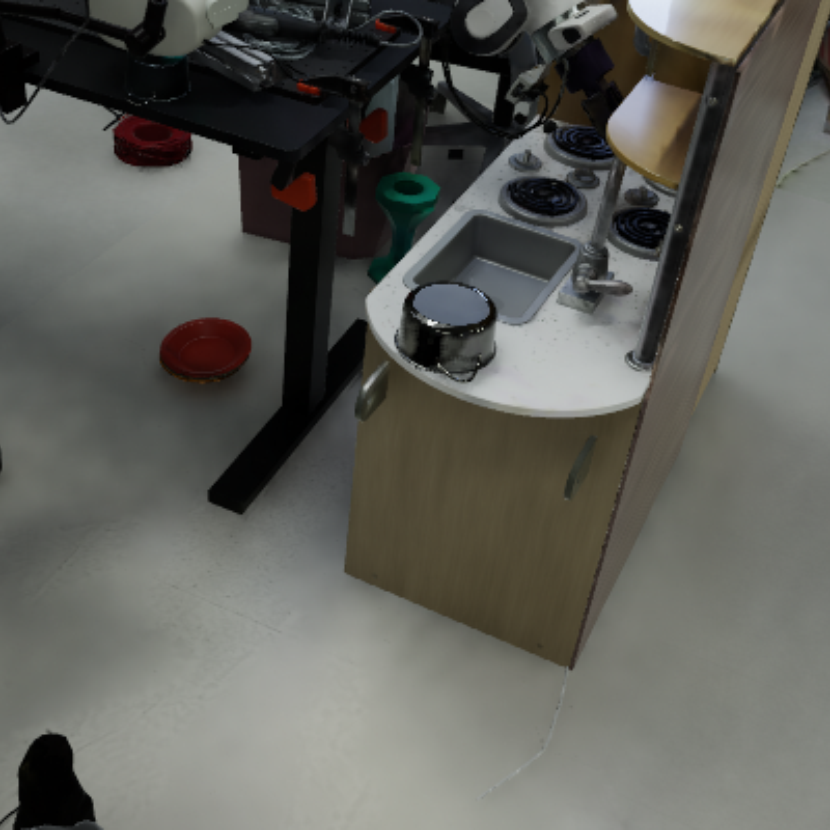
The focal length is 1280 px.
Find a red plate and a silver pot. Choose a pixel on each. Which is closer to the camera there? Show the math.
Red plate: pixel (212, 341), depth ≈ 250.1 cm
Silver pot: pixel (445, 308), depth ≈ 157.6 cm
Compare the depths: 157.6 < 250.1
Answer: silver pot
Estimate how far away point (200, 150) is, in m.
3.158
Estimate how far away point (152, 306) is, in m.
2.627
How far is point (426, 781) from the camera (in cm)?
178.4
